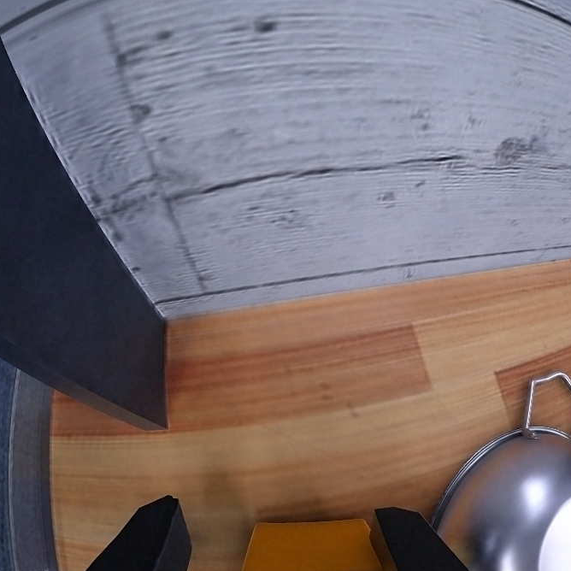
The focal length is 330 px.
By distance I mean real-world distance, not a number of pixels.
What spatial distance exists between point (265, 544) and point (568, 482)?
0.10 meters

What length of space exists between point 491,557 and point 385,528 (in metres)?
0.04

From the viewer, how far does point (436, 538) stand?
0.06m

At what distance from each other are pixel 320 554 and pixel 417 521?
0.089 feet

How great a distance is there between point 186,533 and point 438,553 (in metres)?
0.07

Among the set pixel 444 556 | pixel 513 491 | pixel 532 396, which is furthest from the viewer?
pixel 532 396

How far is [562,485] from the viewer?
0.07 meters

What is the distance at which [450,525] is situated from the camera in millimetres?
80

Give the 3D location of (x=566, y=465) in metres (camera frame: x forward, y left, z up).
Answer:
(0.070, -0.093, -0.058)

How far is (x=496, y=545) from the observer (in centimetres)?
6.2

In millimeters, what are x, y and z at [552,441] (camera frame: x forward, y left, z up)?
(83, -96, -55)

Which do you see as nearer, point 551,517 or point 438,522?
point 551,517

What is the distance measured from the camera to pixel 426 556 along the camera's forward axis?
0.05 metres

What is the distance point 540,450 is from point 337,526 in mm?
74

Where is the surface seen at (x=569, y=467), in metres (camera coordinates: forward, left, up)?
(0.069, -0.094, -0.059)

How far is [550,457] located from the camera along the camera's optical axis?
0.08 m

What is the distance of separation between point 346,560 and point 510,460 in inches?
2.57

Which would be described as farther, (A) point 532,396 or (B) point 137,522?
(A) point 532,396

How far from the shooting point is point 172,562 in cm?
5.9

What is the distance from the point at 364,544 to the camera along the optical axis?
7.1cm

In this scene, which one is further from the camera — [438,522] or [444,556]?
[438,522]

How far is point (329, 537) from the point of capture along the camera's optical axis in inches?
3.03

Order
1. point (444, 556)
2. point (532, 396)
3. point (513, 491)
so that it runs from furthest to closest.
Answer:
point (532, 396) > point (513, 491) > point (444, 556)
